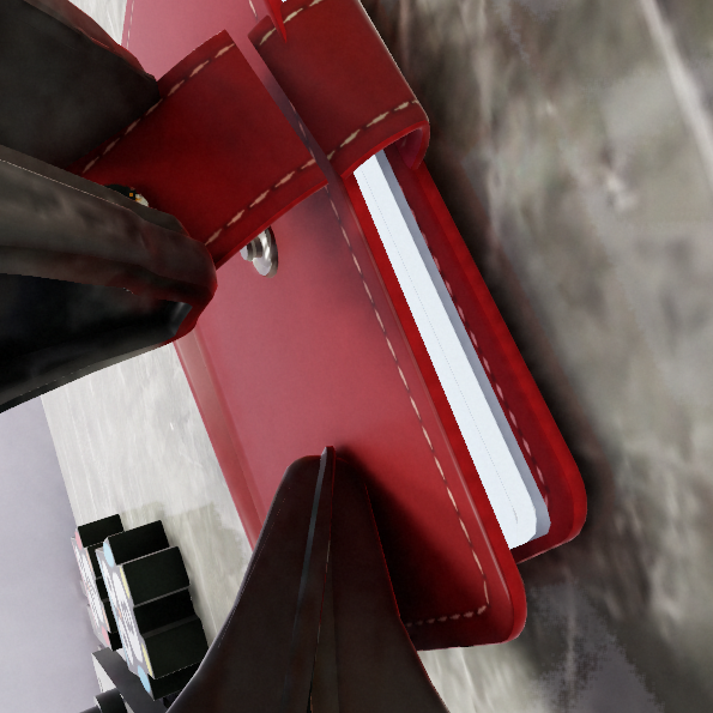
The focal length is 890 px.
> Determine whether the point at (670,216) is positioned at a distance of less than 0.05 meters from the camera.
no
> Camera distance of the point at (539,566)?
Maybe 0.099 meters.
